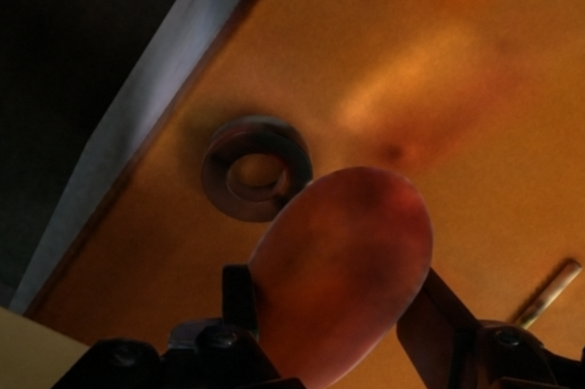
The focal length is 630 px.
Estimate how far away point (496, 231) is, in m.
0.41
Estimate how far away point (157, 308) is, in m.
0.46
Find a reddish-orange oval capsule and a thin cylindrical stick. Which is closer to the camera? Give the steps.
Reddish-orange oval capsule: at (364, 231), depth ≈ 13.2 cm
Thin cylindrical stick: at (569, 269), depth ≈ 41.4 cm
Compare the depths: 13.2 < 41.4
Closer: reddish-orange oval capsule
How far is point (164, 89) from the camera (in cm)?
46.8
